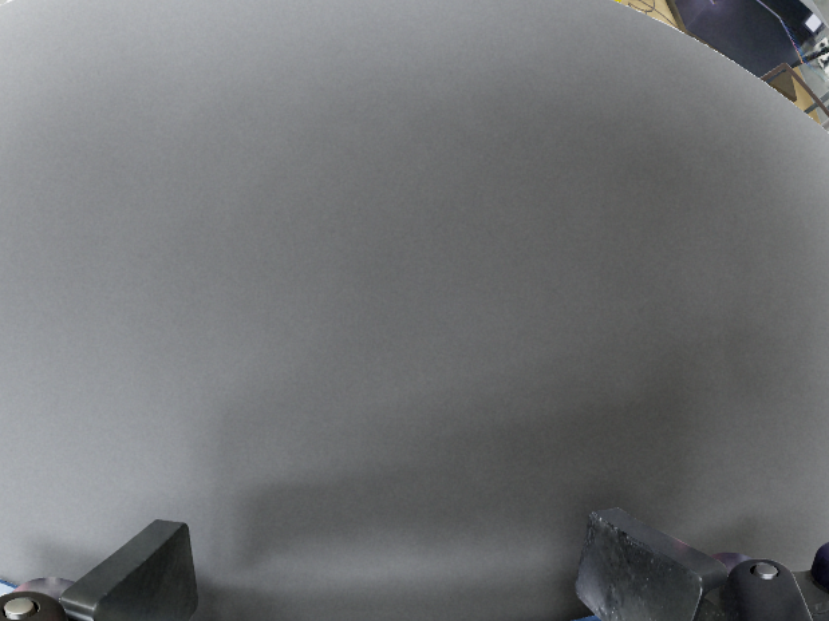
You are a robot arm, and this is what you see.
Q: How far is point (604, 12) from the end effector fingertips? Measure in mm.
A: ~205 mm
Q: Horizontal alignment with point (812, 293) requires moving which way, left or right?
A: right
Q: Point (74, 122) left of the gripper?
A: yes
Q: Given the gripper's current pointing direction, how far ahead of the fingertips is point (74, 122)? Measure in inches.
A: ~0.4 in
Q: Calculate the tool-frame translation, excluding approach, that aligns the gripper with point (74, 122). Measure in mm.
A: left: 99 mm, up: 120 mm
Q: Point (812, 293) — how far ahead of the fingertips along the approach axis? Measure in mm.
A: ~7 mm
